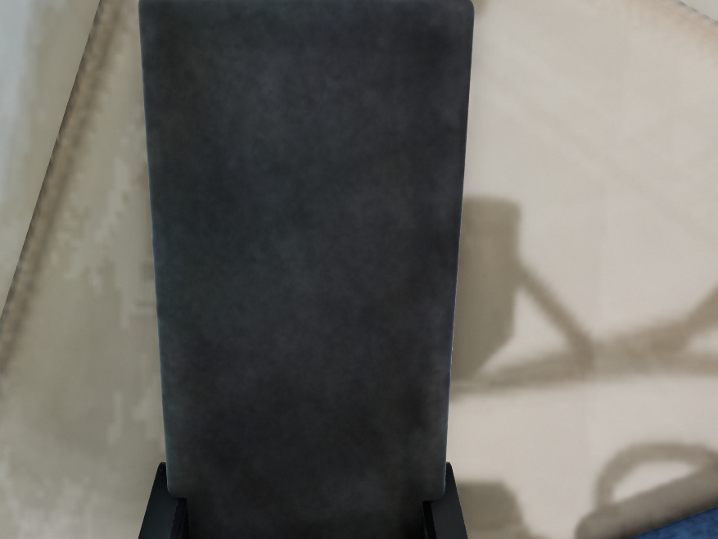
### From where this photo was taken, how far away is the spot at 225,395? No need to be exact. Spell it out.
Nine centimetres.

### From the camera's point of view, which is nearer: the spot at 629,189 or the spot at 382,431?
The spot at 382,431.

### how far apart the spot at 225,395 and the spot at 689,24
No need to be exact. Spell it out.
Twelve centimetres.

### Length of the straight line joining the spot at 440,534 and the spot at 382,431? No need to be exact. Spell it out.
Two centimetres.

